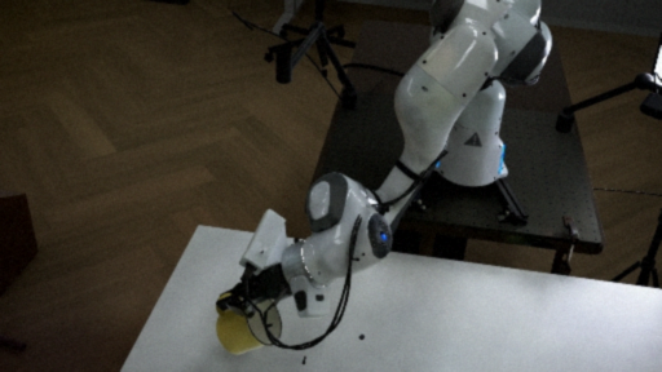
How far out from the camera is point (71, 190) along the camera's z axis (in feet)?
10.054

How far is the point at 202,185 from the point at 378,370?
6.274 ft

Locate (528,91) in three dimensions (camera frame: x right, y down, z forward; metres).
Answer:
(0.608, -0.293, 2.250)

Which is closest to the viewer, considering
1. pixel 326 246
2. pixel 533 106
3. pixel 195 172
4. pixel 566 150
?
pixel 326 246

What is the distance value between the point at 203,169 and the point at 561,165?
179.3 cm

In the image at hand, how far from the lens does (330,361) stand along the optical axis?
4.562 ft

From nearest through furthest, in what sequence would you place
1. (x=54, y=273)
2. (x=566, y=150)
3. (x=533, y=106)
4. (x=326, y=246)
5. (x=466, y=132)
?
(x=326, y=246)
(x=466, y=132)
(x=566, y=150)
(x=533, y=106)
(x=54, y=273)

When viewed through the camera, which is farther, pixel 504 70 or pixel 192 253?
pixel 192 253

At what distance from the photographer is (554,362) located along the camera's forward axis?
55.52 inches

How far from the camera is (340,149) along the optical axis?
6.214ft

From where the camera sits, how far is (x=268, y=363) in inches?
54.29

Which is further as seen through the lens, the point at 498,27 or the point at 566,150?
the point at 566,150

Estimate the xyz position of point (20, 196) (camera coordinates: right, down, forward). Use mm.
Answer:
(-1082, 38, 2539)

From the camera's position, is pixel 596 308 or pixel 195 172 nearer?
pixel 596 308

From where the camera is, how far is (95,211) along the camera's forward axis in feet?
9.689

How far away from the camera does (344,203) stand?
3.855 ft

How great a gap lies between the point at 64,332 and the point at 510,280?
1.524m

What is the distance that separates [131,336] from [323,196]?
1.452 m

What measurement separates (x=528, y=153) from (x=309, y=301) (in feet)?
3.163

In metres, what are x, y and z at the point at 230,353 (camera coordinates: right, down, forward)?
(-0.192, 0.320, 1.397)

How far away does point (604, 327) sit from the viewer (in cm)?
149.4

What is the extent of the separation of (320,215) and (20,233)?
5.765 feet

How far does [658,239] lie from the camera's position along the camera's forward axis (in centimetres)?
211.5
